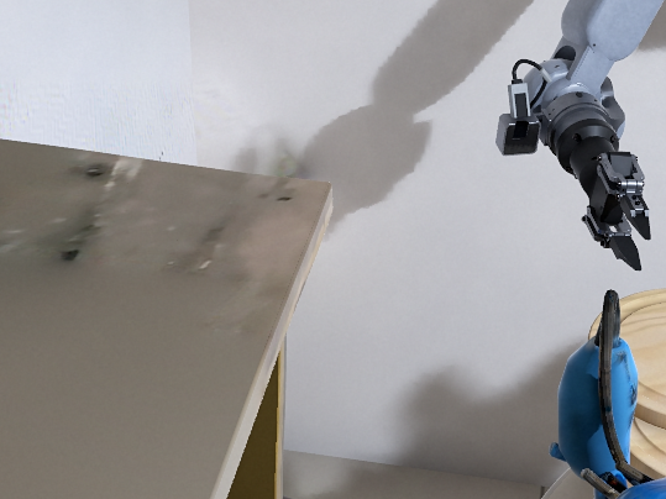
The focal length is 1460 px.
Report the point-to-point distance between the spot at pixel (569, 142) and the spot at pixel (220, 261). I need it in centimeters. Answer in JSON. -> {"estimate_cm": 77.2}
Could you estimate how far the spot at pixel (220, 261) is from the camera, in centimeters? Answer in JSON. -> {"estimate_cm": 88.2}
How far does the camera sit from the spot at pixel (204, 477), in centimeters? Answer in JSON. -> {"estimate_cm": 72.5}
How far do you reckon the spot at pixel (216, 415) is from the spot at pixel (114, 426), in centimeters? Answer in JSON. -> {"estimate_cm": 5.3}
